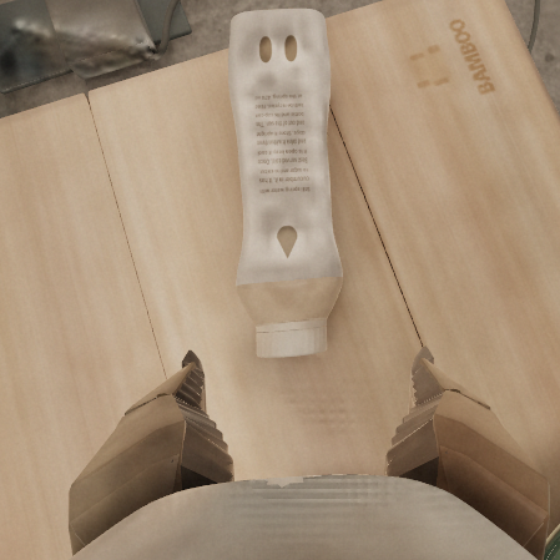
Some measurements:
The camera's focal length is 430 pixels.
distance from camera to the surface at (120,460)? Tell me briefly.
Somewhere near 10 centimeters.
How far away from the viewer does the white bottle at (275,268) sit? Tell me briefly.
Close to 22 centimeters.
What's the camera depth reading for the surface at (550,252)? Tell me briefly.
Estimated at 27 centimeters.
